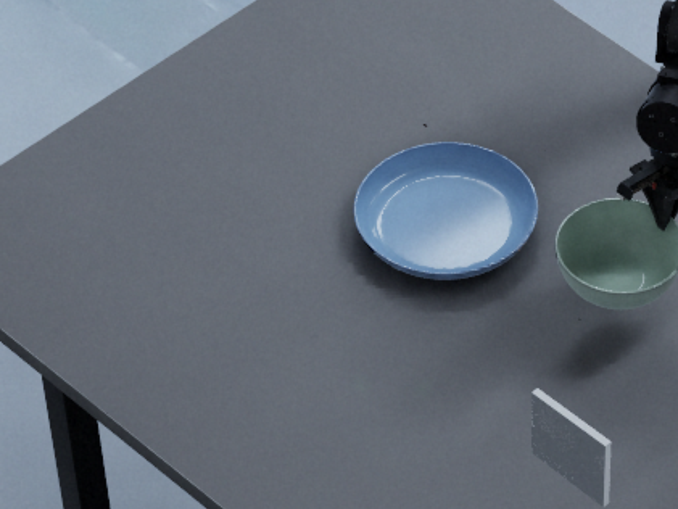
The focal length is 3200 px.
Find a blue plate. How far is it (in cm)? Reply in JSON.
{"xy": [395, 210], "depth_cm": 345.4}
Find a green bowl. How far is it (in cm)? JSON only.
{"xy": [611, 264], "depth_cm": 333.6}
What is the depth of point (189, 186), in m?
3.481
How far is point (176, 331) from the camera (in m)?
3.333
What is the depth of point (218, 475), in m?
3.198
